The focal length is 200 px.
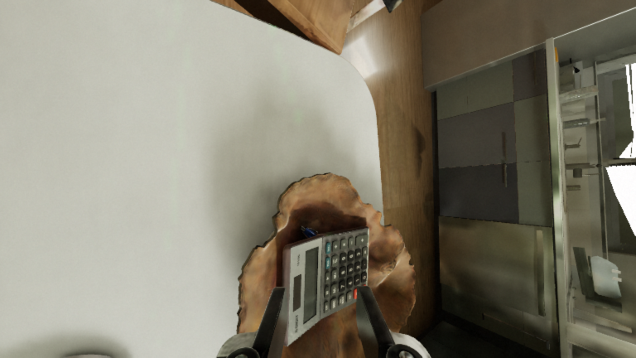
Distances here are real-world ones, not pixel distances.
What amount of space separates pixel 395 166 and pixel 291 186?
1.673 meters

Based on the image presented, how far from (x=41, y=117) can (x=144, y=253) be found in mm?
122

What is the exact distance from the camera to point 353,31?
144.8 cm

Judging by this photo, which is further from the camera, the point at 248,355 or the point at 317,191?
the point at 317,191

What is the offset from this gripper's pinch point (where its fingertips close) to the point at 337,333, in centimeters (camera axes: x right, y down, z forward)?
(2.4, 14.1, 16.0)

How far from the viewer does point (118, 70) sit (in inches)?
6.57

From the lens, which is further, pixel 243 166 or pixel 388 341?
pixel 243 166

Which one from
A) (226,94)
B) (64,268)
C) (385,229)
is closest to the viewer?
(64,268)

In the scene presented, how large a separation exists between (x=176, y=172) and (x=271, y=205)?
0.333 feet

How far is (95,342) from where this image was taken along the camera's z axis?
0.155m

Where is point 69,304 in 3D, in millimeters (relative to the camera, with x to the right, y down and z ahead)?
(-183, 92, 147)

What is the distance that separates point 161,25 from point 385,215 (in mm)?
1646

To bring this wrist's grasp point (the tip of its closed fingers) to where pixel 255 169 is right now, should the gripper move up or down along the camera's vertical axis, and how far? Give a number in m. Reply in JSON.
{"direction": "up", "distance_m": 0.077}

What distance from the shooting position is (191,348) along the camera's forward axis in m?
0.192

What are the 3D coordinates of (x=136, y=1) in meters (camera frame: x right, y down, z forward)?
(-0.159, -0.155, 0.175)

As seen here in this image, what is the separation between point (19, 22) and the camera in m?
0.138

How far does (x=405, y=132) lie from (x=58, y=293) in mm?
2026

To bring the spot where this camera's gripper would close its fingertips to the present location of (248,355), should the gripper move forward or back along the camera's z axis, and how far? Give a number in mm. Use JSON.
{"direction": "back", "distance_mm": 45}

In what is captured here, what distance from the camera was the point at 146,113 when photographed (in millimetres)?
177

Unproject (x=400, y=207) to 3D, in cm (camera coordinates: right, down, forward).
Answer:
(71.8, 24.9, 175.0)

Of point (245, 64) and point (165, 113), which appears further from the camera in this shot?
point (245, 64)

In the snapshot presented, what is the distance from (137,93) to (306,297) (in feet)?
0.839

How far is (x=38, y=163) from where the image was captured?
14.1 cm

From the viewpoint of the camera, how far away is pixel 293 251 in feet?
0.671

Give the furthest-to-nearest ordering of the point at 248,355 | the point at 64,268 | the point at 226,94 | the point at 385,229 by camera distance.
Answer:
the point at 385,229, the point at 226,94, the point at 64,268, the point at 248,355

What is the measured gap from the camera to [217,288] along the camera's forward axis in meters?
0.207

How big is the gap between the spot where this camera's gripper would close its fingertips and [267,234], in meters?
0.146
